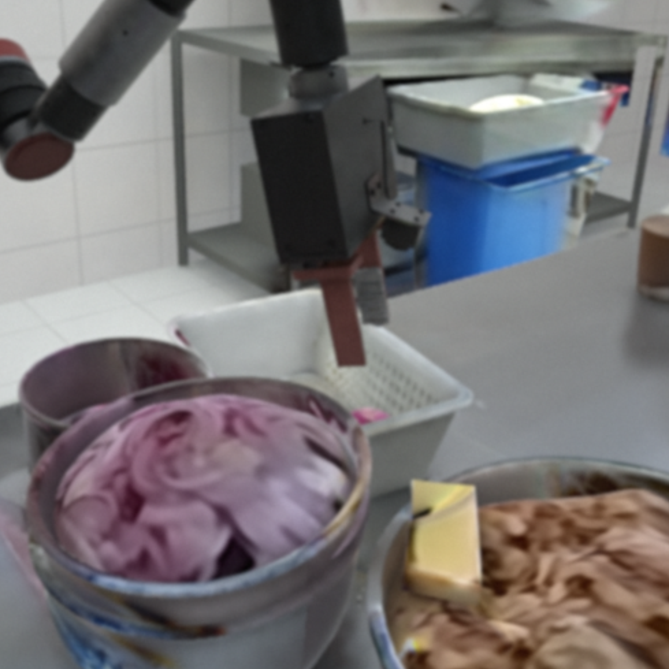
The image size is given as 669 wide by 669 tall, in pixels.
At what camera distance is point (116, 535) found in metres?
0.418

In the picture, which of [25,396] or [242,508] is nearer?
[242,508]

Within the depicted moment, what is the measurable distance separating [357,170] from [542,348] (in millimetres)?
389

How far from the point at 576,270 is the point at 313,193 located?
627 mm

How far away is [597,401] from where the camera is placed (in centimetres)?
76.4

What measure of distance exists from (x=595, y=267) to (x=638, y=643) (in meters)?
0.728

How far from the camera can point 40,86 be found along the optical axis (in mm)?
887

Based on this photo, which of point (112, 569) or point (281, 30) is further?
point (281, 30)

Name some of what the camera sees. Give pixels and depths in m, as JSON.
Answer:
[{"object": "yellow butter block", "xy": [454, 536], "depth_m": 0.445}, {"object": "grey tub", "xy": [449, 121], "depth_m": 2.425}]

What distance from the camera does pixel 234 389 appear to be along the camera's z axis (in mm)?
531

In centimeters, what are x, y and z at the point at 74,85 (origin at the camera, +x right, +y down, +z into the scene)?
(-24.1, -23.1, 81.4)

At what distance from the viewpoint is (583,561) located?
16.90 inches

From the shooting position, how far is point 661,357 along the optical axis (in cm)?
84.4

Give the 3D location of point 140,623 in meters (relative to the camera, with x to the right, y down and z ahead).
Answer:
(-0.084, 0.125, 0.396)

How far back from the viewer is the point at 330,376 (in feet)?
2.505

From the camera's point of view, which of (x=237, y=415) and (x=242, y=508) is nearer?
(x=242, y=508)

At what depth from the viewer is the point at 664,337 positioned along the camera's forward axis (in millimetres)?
886

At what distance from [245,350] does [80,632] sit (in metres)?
0.359
